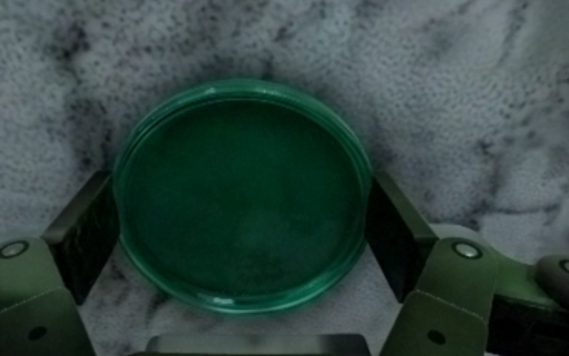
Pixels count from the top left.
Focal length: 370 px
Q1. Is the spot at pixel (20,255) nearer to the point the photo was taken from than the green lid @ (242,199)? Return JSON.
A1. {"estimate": true}

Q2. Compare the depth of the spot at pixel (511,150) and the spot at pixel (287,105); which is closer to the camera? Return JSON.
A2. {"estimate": "spot at pixel (287,105)"}

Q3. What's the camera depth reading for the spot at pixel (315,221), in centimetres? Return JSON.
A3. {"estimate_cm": 13}

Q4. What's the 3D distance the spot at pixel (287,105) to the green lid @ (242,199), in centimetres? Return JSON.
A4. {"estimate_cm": 4}

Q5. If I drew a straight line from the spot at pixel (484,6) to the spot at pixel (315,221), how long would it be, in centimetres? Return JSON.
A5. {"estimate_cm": 8}

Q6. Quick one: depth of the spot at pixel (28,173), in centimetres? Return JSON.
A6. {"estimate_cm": 12}

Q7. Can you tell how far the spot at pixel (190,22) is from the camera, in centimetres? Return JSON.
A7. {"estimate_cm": 10}

